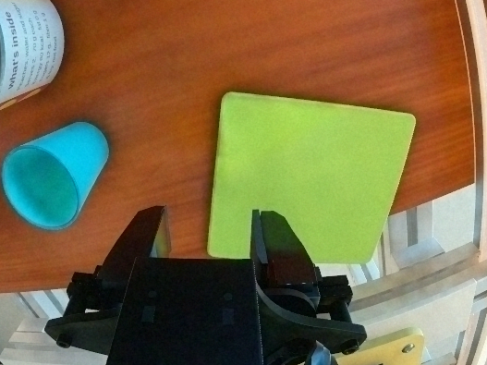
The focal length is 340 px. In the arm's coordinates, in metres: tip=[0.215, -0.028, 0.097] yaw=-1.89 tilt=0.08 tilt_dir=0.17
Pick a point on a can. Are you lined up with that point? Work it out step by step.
Can: pixel (30, 38)
Spot straight below the gripper: (214, 189)
Offset right in the image ≈ -0.079 m
Offset up in the image ≈ 0.083 m
Image right, in the arm's axes = (cos(yaw), sin(yaw)) = (cos(-1.89), sin(-1.89)) = (-0.314, -0.949)
Image up, in the arm's axes = (-sin(yaw), cos(yaw)) = (0.949, -0.314)
Move = offset right * image right + offset up * image up = -0.079 * (-0.314, -0.949) + 0.083 * (0.949, -0.314) = (0.104, 0.049) m
Goal = tip + move = (0.215, -0.028) + (0.104, 0.049) = (0.319, 0.021) m
Distance to move = sqrt(0.104^2 + 0.049^2) = 0.115 m
Lined up (within 0.02 m)? 0.115 >= 0.02, so no
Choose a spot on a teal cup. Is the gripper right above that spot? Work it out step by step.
Teal cup: pixel (42, 185)
Spot straight below the gripper: (214, 189)
Offset right in the image ≈ -0.087 m
Offset up in the image ≈ 0.010 m
Image right, in the arm's axes = (cos(yaw), sin(yaw)) = (cos(-1.89), sin(-1.89)) = (-0.314, -0.949)
Image up, in the arm's axes = (-sin(yaw), cos(yaw)) = (0.949, -0.314)
Move = offset right * image right + offset up * image up = -0.087 * (-0.314, -0.949) + 0.010 * (0.949, -0.314) = (0.037, 0.079) m
Goal = tip + move = (0.215, -0.028) + (0.037, 0.079) = (0.252, 0.051) m
Distance to move = sqrt(0.037^2 + 0.079^2) = 0.087 m
Lined up (within 0.02 m)? 0.087 >= 0.02, so no
